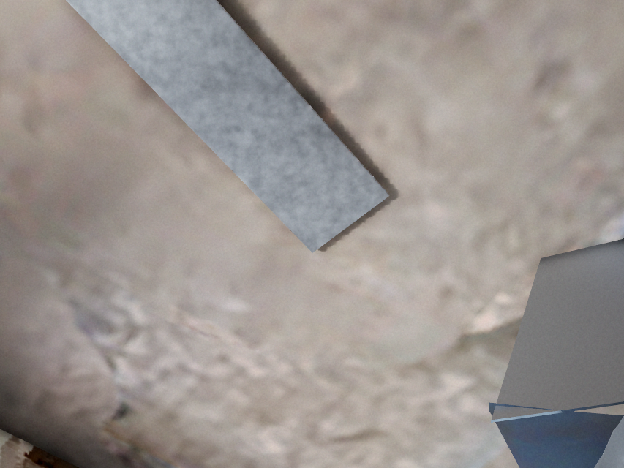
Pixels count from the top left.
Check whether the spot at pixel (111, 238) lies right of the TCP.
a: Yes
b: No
b: No
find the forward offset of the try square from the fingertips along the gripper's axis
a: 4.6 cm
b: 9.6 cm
b: 9.6 cm
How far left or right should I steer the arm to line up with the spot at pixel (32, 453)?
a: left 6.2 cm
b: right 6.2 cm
a: left 6.2 cm
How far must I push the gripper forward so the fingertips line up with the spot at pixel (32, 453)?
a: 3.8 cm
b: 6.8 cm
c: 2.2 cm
b: 6.8 cm
